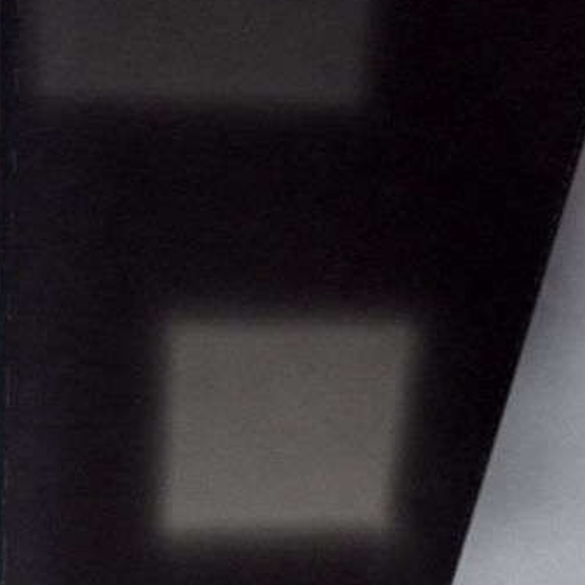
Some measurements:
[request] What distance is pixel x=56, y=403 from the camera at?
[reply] About 13.2 centimeters.
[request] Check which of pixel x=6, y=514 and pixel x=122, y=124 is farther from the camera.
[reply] It would be pixel x=6, y=514.
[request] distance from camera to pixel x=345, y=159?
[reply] 12.3 centimeters, roughly.
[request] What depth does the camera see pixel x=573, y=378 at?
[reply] I'd estimate 15.7 centimeters.
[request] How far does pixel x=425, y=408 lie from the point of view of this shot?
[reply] Maybe 14.2 centimeters.
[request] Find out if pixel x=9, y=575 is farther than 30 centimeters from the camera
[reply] no
